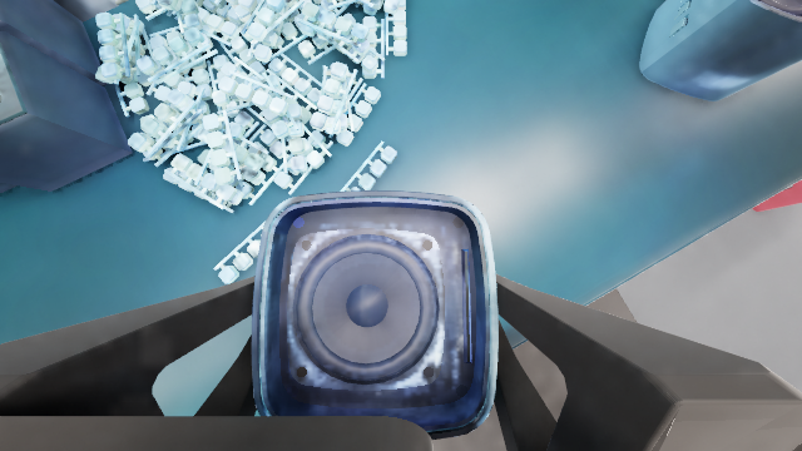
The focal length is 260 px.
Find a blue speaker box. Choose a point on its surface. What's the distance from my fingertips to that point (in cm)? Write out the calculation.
Where the fingertips would meet: at (382, 280), depth: about 11.1 cm
Blue speaker box: at (409, 320), depth: about 8.6 cm
Ahead = object depth - fingertip depth = 8.6 - 11.1 = -2.5 cm
Right of the fingertips: about 1.1 cm
Down from the fingertips: about 0.8 cm
Straight-line distance = sqrt(ahead^2 + right^2 + down^2) = sqrt((-2.5)^2 + 1.1^2 + 0.8^2) = 2.8 cm
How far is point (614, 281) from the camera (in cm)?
19.0
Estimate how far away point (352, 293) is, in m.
0.088
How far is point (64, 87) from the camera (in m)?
0.172
